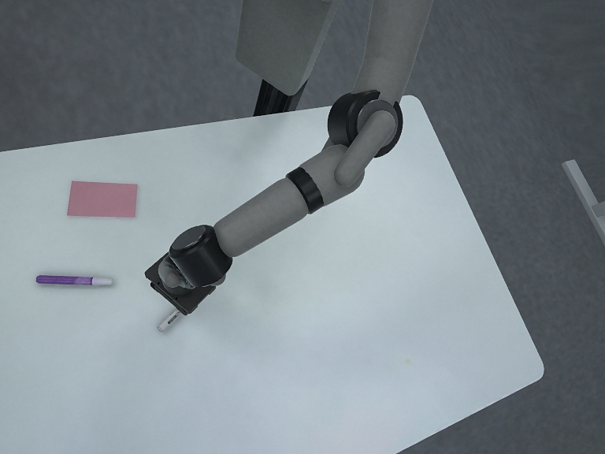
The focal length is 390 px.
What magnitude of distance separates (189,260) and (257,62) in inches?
22.43

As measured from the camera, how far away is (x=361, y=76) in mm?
523

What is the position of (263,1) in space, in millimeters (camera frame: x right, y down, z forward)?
(-73, -422, 736)

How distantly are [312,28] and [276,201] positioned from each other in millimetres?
410

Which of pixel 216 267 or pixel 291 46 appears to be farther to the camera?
pixel 291 46

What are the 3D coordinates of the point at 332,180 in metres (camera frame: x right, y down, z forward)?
(0.040, -0.061, 0.514)

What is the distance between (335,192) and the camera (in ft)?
1.715

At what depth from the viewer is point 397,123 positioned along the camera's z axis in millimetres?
527

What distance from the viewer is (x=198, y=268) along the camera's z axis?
18.92 inches

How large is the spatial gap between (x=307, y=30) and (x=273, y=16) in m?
0.074

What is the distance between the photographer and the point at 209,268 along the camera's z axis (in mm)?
485

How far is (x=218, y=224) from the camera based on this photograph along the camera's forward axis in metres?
0.502

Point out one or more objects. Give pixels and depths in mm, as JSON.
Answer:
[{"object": "pink paper rectangle", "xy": [98, 201], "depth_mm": 793}, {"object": "purple glue pen", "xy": [64, 280], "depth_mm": 718}]

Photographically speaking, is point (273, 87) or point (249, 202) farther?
point (273, 87)

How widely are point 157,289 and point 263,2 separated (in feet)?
1.828

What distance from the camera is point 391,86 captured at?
51.1 centimetres

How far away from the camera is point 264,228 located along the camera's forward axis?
0.501 meters
